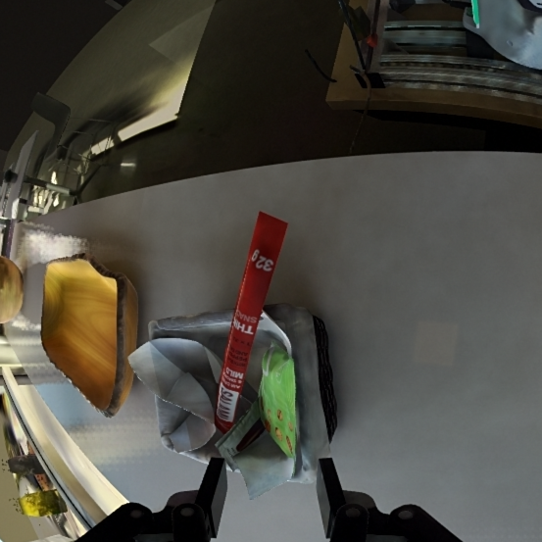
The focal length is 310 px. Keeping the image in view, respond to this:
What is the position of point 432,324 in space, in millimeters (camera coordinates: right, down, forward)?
(143, 49, 242)

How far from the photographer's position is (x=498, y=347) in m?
0.21

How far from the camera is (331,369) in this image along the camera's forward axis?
0.28m

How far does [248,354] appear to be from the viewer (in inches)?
9.39

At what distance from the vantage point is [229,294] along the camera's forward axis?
0.37m

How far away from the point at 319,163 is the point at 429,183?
12.4 centimetres

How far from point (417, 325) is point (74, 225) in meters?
0.79

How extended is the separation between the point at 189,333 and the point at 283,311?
0.16 metres

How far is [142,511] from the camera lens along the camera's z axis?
81mm

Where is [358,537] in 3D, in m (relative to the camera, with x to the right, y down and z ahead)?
(0.028, 0.088, 0.070)

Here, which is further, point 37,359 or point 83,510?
point 37,359

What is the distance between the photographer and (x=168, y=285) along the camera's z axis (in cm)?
43.3

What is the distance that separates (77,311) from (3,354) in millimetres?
1214

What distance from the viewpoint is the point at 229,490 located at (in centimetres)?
33.9

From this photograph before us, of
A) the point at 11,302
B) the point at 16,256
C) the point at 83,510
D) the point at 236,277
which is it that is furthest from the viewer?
the point at 16,256

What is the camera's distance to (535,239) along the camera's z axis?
0.20 meters

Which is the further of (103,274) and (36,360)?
(36,360)
